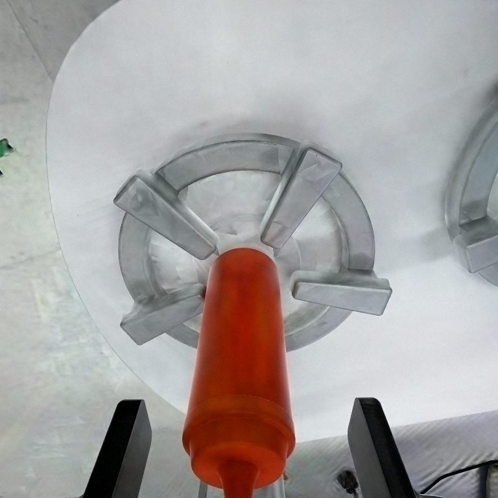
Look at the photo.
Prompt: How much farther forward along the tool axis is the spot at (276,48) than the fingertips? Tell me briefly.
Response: 8.5 centimeters from the fingertips.

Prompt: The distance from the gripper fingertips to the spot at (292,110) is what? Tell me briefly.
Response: Around 11.8 centimeters to the spot at (292,110).

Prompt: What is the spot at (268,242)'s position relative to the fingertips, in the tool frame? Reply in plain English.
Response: Roughly 1.0 centimeters to the right, 2.7 centimeters up and 6.0 centimeters forward.

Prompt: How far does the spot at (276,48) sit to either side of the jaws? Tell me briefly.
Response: 1.2 centimeters to the right, more or less.

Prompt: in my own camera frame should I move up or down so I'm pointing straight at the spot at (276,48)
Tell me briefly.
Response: Needs to go up.

